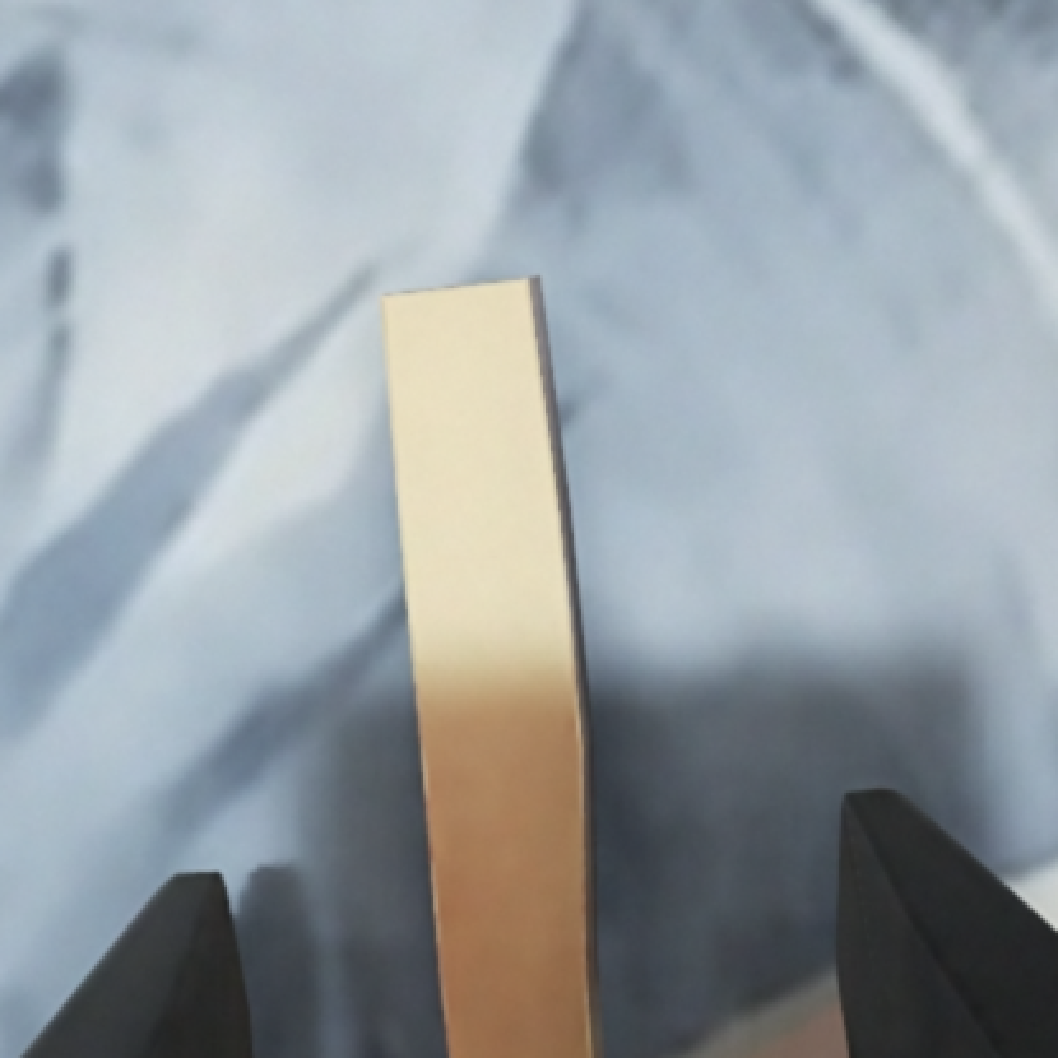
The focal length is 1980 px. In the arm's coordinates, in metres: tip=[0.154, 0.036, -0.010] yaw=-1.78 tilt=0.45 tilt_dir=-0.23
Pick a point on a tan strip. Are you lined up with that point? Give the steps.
Tan strip: at (444, 401)
Going straight down, the gripper lands at: (526, 819)
Error right in the image ≈ -0.004 m
Error up in the image ≈ 0.028 m
Image right, in the arm's axes = (cos(yaw), sin(yaw)) = (cos(-1.78), sin(-1.78)) = (-0.208, -0.978)
Image up, in the arm's axes = (-sin(yaw), cos(yaw)) = (0.978, -0.208)
Move = error right × image right + error up × image up = -0.004 × (-0.208, -0.978) + 0.028 × (0.978, -0.208) = (0.028, -0.002) m
Goal = tip + move = (0.154, 0.036) + (0.028, -0.002) = (0.182, 0.034) m
Distance to move = √(0.028² + (-0.002)²) = 0.028 m
Lined up (within 0.02 m)? 0.028 ≥ 0.02, so no
